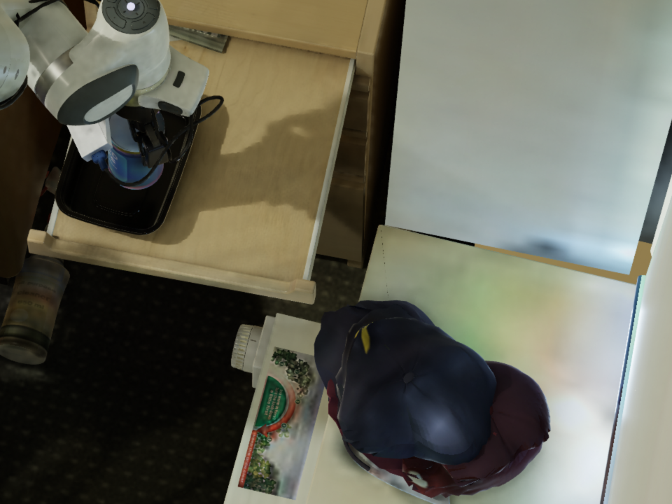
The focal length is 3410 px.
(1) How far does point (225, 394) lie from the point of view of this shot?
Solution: 16.9 ft
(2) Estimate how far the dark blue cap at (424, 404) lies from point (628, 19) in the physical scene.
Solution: 2.1 ft
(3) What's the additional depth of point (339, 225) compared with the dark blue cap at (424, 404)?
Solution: 3.0 ft
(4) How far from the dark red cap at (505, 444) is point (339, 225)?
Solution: 3.1 ft
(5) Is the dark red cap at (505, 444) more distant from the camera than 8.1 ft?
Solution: yes
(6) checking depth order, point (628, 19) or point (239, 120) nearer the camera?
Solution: point (628, 19)
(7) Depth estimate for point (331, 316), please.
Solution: 14.1 ft
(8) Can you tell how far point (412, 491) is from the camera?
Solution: 14.0 ft
